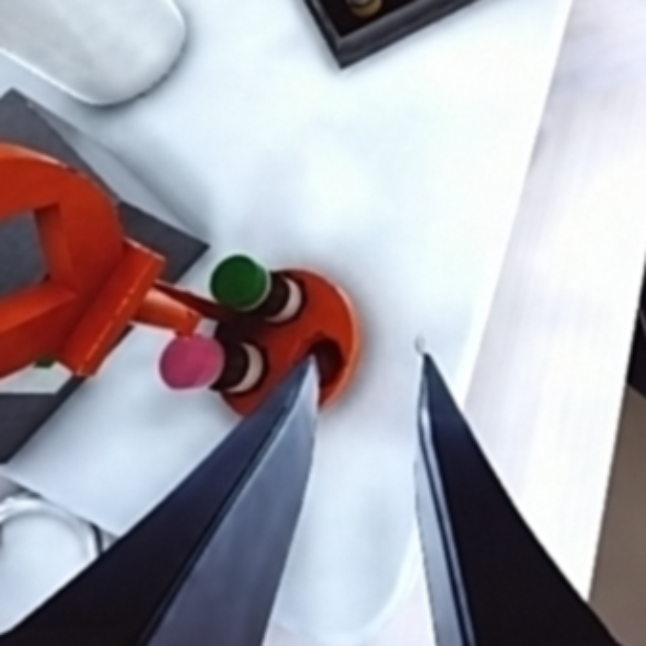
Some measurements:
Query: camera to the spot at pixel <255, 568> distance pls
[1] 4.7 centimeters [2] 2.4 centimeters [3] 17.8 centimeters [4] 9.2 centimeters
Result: [4] 9.2 centimeters
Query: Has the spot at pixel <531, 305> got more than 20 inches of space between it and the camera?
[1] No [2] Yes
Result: [1] No
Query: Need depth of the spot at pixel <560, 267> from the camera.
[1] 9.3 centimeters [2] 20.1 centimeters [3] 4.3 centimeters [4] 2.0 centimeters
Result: [2] 20.1 centimeters
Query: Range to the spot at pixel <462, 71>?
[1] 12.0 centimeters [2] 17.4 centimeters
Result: [2] 17.4 centimeters
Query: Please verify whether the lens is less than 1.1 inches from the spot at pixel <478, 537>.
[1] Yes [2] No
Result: [2] No
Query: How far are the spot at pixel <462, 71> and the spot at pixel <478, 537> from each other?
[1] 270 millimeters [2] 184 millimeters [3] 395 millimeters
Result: [2] 184 millimeters
